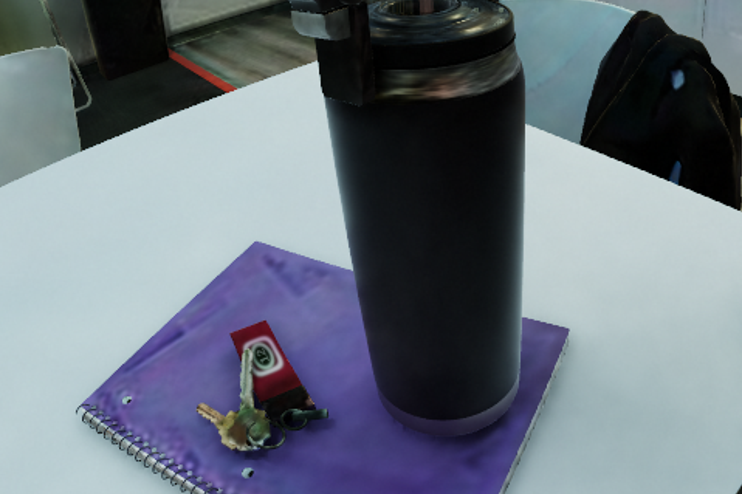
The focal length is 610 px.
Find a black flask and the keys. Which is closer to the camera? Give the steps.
Black flask: pixel (459, 254), depth ≈ 25.1 cm
Keys: pixel (236, 431), depth ≈ 31.3 cm
Compare the depths: 25.1 < 31.3
Closer to the camera: black flask
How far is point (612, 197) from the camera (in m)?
0.54
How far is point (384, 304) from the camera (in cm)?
27.2
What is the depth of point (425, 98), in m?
0.22
